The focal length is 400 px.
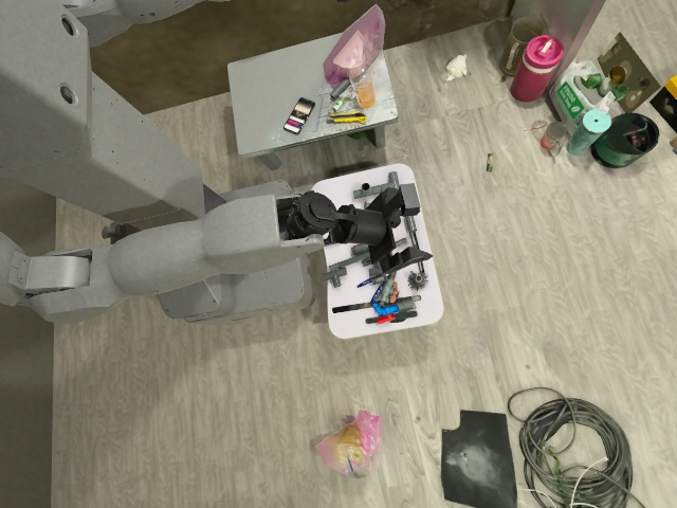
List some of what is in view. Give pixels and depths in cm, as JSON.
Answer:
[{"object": "pink container", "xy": [535, 72], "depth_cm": 155.3}, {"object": "coiled grey cable", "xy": [598, 489], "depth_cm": 136.6}, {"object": "black sheet", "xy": [467, 456], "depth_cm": 146.9}, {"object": "pink plastic bag", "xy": [352, 463], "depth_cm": 142.4}, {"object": "crumpled white tissue", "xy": [458, 64], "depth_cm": 180.1}]

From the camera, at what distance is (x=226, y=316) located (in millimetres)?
1539

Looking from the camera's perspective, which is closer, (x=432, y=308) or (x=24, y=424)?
(x=432, y=308)

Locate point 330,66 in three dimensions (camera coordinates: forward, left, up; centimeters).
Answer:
(158.9, 3.1, 74.3)

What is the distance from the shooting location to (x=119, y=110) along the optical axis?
77.7 cm

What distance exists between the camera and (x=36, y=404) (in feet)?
5.750

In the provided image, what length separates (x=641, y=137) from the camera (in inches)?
60.67

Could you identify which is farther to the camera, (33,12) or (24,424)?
(24,424)

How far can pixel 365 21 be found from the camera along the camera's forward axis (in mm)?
1539

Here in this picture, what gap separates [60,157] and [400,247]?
1.038m

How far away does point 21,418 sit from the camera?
1.677m

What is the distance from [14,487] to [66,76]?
1.797 m

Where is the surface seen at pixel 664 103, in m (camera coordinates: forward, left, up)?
(1.568, -1.274, 0.589)

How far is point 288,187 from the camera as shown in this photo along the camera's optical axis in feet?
5.204

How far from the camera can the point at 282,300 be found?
1.485 m

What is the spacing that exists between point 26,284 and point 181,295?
80.5 centimetres

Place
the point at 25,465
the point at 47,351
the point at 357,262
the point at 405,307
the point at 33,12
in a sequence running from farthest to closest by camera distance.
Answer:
the point at 47,351 → the point at 25,465 → the point at 357,262 → the point at 405,307 → the point at 33,12

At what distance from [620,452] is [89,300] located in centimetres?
166.4
